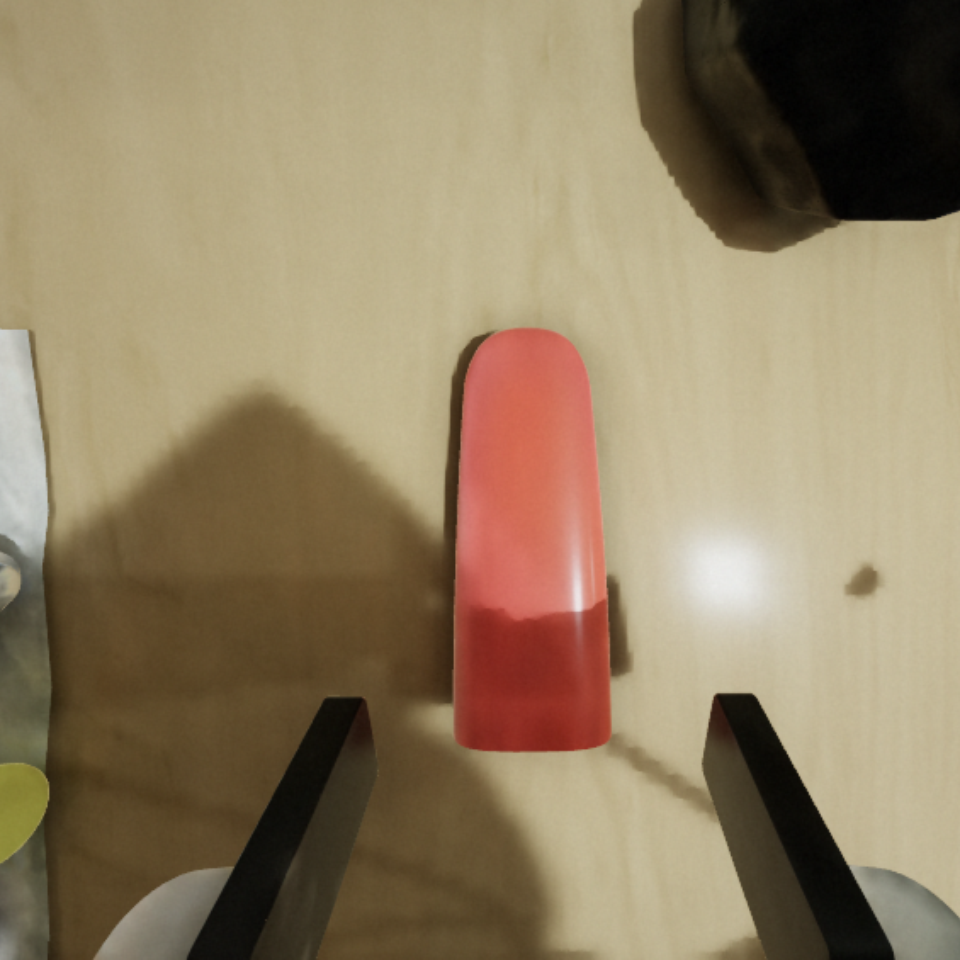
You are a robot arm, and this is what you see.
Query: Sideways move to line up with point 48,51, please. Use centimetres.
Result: 14.4 centimetres to the left
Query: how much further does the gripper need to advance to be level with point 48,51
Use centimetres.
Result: 9.8 centimetres
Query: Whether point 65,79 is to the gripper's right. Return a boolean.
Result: False
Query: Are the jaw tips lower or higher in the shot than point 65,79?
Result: Lower
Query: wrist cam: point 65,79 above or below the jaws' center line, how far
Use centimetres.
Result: 13.9 centimetres up
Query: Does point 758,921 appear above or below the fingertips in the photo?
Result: Below
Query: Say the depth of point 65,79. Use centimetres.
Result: 13.2 centimetres
